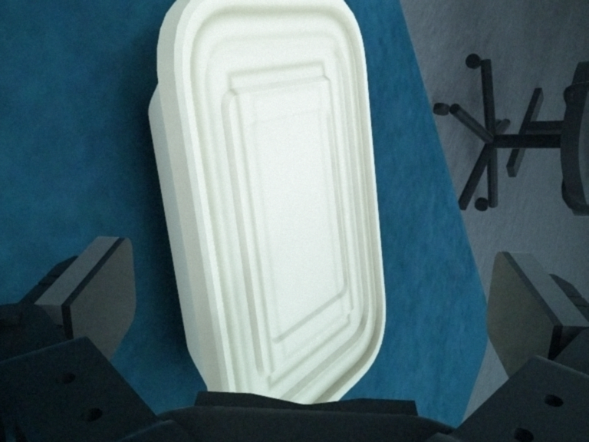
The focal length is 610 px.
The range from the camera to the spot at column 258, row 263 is 9 inches.
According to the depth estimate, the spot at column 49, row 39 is 8 inches from the camera.
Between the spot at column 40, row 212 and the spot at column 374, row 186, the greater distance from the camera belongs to the spot at column 374, row 186.
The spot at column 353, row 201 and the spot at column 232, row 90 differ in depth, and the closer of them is the spot at column 232, row 90.
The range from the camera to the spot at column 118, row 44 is 9 inches.
